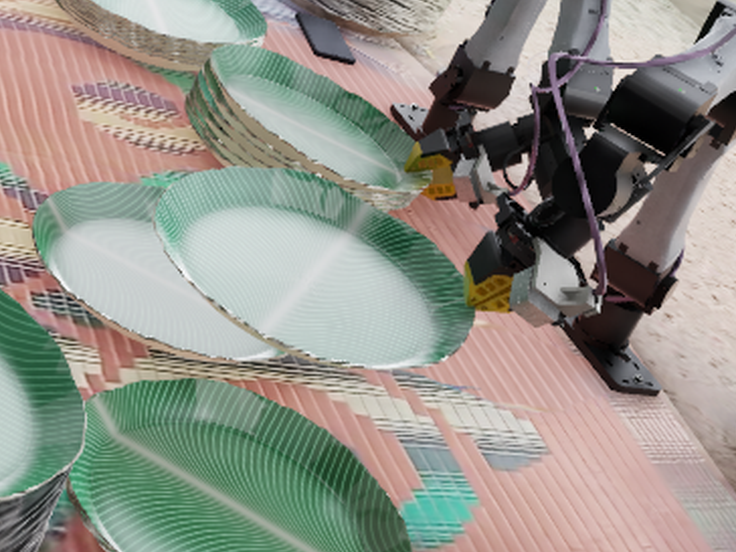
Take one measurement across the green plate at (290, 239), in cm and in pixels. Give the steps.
True size ≈ 32.1 cm
Opposite edges: (165, 188), (458, 351)
Size in the image = sqrt((458 - 165)^2 + (351 - 188)^2) = 335 px
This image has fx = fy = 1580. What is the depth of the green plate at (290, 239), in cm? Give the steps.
Distance = focal length * true size / size in the image = 1580 * 32.1 / 335 = 151.4 cm
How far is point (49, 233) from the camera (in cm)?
165.7
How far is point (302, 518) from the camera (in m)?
1.402
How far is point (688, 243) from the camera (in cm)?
227.0
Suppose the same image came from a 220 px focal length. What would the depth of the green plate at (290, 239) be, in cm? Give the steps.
Distance = focal length * true size / size in the image = 220 * 32.1 / 335 = 21.1 cm
